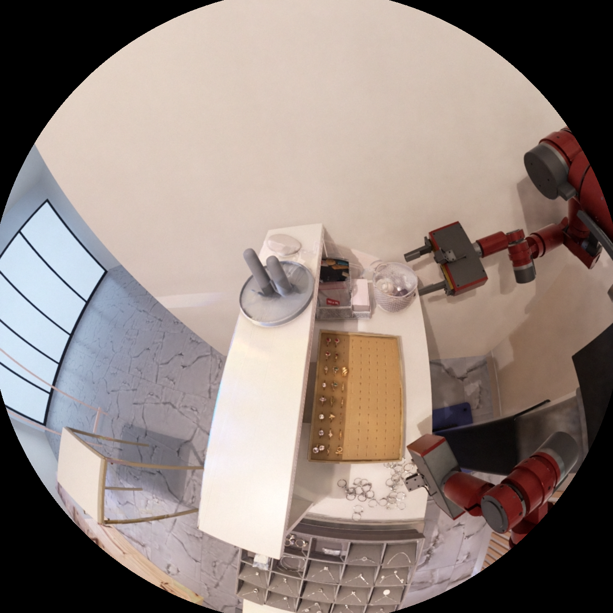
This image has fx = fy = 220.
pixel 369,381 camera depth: 0.449 meters
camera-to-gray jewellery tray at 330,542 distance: 0.251 meters
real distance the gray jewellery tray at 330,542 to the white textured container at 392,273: 0.688 meters
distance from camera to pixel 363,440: 0.377 meters
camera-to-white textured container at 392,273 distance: 0.587 meters
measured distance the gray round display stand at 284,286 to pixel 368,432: 0.338 meters
